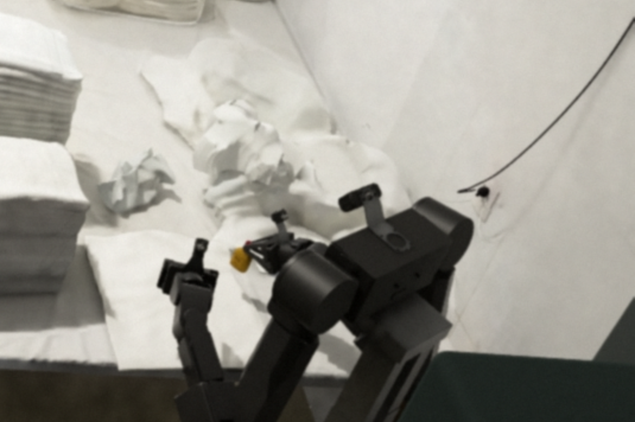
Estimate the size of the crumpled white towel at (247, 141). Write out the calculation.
True size ≈ 20.5 cm
Opposite edges: (204, 132), (283, 149)
Size in pixels = √((283 − 204)² + (149 − 132)²) = 81 px
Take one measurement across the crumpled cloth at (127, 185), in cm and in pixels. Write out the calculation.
True size ≈ 19.6 cm
Opposite edges: (104, 203), (164, 158)
Size in pixels = √((164 − 104)² + (203 − 158)²) = 75 px
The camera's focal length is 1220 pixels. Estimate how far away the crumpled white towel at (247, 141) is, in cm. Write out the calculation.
Distance = focal length × true size ÷ size in pixels = 1220 × 20.5 ÷ 81 = 308.8 cm
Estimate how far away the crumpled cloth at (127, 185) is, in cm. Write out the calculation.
Distance = focal length × true size ÷ size in pixels = 1220 × 19.6 ÷ 75 = 318.8 cm
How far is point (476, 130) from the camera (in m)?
2.961
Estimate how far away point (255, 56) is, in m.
3.698
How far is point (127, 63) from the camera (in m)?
3.582
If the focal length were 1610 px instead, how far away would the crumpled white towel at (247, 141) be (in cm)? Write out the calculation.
Distance = focal length × true size ÷ size in pixels = 1610 × 20.5 ÷ 81 = 407.5 cm
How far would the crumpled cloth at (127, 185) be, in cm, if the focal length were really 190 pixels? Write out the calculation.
Distance = focal length × true size ÷ size in pixels = 190 × 19.6 ÷ 75 = 49.7 cm
